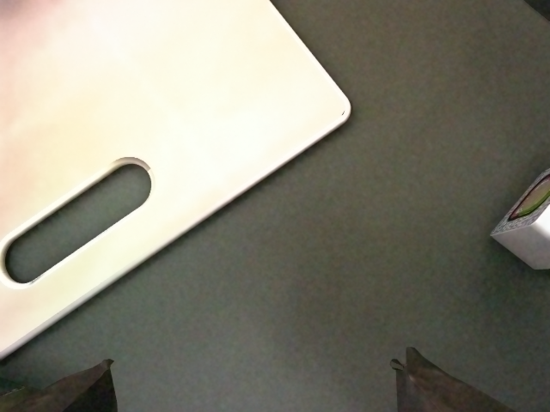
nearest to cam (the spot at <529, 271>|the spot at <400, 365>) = spot at <400, 365>
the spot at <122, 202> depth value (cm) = 19
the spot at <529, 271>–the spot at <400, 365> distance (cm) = 12
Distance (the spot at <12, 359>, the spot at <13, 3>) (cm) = 18
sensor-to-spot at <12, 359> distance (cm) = 18
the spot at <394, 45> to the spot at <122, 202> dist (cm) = 15
